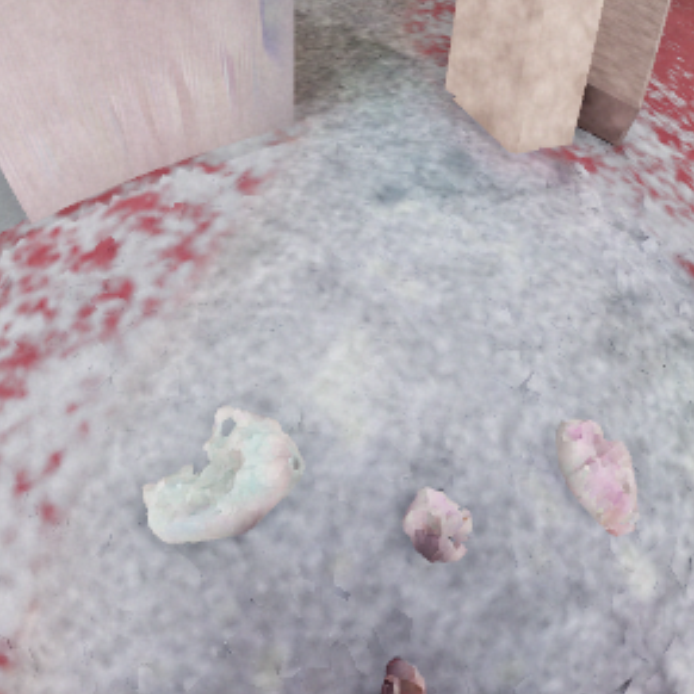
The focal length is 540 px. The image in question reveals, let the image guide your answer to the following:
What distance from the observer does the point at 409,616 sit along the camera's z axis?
0.16 m

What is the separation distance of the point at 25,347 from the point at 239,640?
151mm

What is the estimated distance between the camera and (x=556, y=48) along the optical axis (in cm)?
25.8

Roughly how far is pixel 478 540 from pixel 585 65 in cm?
27.3

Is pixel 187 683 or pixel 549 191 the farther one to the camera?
pixel 549 191

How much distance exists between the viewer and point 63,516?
0.17 m

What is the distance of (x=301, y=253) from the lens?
235mm

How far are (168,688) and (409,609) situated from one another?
8.6 centimetres

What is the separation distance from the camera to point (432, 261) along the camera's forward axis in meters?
0.24

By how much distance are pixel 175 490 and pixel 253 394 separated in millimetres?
48

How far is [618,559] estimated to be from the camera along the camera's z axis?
0.17 meters

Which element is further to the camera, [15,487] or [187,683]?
[15,487]

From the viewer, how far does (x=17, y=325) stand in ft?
0.70

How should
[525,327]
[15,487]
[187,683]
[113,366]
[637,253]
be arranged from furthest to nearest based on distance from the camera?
[637,253] > [525,327] > [113,366] > [15,487] > [187,683]

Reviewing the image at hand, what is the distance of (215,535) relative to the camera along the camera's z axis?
16.7 centimetres

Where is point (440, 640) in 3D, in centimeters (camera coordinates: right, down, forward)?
(3.1, 9.6, 15.8)

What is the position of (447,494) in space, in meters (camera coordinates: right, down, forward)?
(0.035, 0.050, 0.179)
